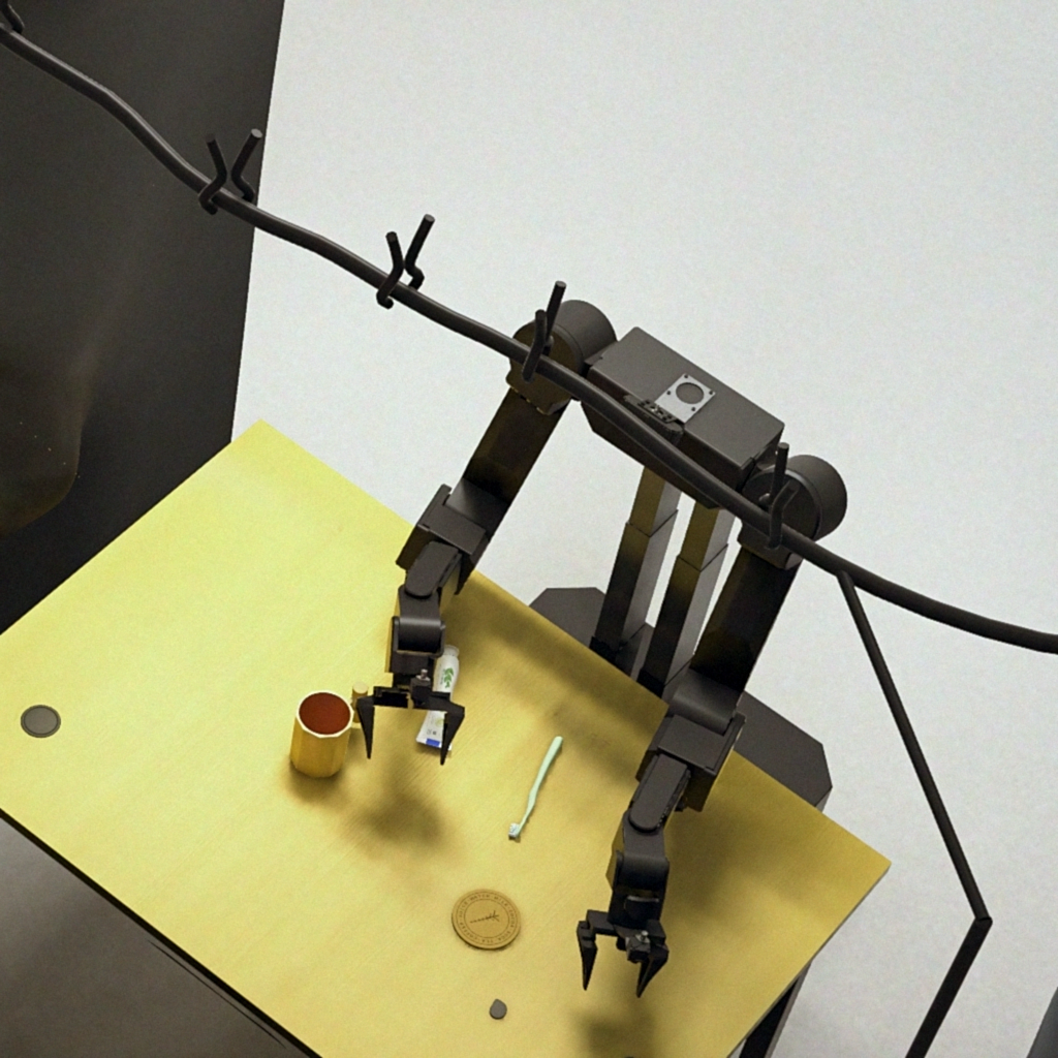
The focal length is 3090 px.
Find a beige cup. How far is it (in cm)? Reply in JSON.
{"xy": [319, 741], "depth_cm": 434.0}
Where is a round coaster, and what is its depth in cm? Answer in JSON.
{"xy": [499, 915], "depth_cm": 430.9}
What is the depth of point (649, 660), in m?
4.794
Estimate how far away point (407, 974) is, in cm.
423.4
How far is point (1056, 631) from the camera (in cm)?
577.4
